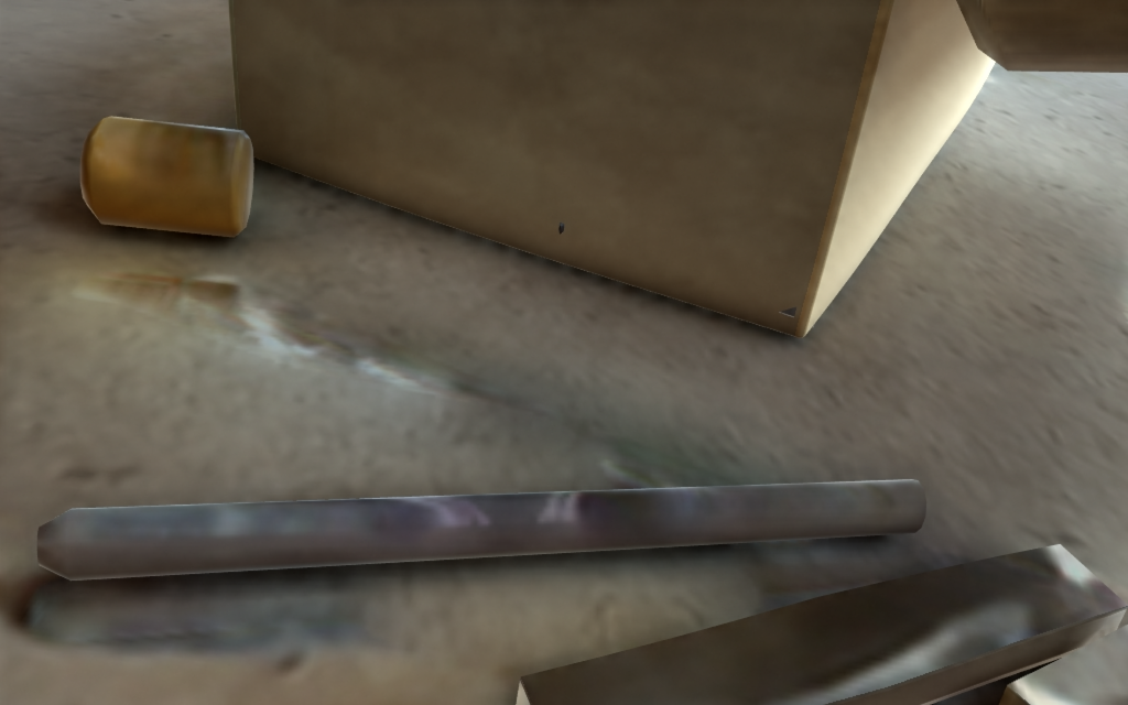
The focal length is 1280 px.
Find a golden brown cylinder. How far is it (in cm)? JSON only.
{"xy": [212, 179], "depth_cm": 31.4}
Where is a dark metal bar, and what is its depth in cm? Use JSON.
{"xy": [63, 543], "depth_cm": 21.1}
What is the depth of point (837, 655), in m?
0.215
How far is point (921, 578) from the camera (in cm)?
23.5
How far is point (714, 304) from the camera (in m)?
0.329
